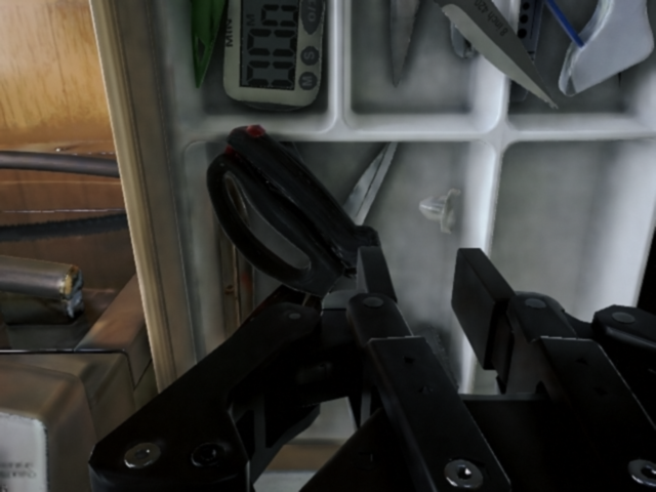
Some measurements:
(1) How far back from the lens is the black handled shears located at (321, 216)?
Solution: roughly 12.0 inches
(2) What's the distance between point (641, 332) and point (93, 88)?
Solution: roughly 44.9 inches
(3) Determine whether point (93, 88) is positioned at a distance of less than 100 inches from the camera. Reply YES or NO.
Solution: YES
(4) What's the front-to-back distance from point (100, 392) to point (69, 112), relative to the camera?
Solution: roughly 30.3 inches
